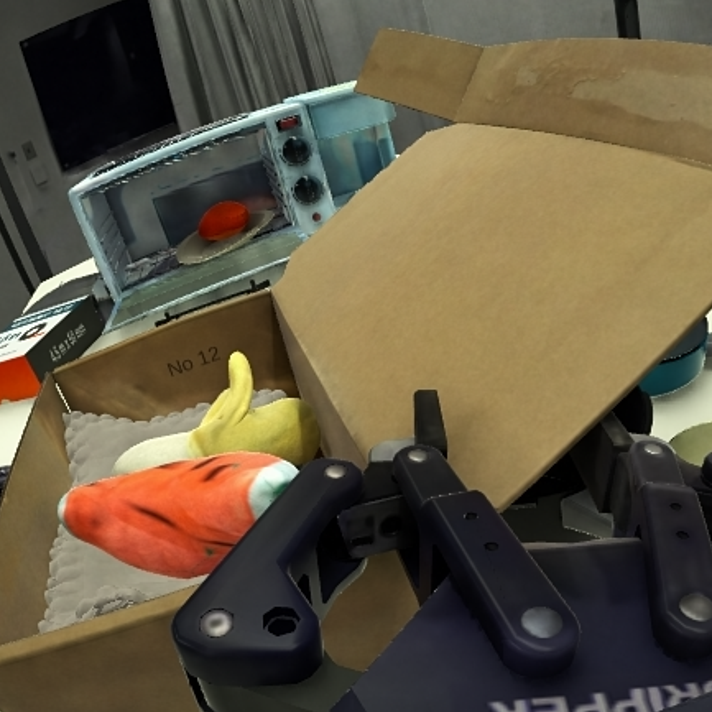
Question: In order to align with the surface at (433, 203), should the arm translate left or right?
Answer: left

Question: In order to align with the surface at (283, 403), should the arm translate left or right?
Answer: left

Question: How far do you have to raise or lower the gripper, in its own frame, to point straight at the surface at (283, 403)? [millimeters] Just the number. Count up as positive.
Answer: -58

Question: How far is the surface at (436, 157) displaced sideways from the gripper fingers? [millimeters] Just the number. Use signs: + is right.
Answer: -8

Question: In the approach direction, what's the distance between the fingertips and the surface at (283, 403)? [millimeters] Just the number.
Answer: 128

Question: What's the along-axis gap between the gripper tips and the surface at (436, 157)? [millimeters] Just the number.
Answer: 194

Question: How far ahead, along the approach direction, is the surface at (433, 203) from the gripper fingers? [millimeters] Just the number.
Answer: 140

